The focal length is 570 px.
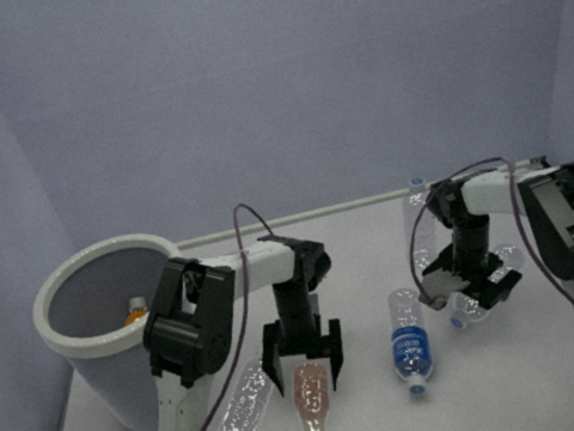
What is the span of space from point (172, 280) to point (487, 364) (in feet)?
1.985

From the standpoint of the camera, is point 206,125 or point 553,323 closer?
point 553,323

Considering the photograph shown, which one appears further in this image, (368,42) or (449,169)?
(449,169)

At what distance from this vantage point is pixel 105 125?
122.6 cm

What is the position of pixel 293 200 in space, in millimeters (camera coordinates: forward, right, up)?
(1418, 16, 37)

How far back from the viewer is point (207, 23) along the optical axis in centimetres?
113.2

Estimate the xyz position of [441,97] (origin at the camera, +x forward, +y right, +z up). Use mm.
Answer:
(1310, 352, 268)

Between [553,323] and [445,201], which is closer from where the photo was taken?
[445,201]

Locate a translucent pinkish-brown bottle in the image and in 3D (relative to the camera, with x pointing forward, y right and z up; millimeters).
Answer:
[312, 402], at (935, 42, -308)

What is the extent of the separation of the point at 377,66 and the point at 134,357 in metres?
0.789

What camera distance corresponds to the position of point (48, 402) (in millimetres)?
1077

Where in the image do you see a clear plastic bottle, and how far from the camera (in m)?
(419, 354), 0.965 m

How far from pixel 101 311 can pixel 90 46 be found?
52.9cm

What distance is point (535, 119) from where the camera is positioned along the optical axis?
1.381m

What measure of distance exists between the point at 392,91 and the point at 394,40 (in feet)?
0.386

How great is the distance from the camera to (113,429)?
102.9cm

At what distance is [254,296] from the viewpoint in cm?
123.5

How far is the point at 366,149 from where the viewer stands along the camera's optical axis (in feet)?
4.465

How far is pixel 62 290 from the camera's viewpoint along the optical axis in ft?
3.200
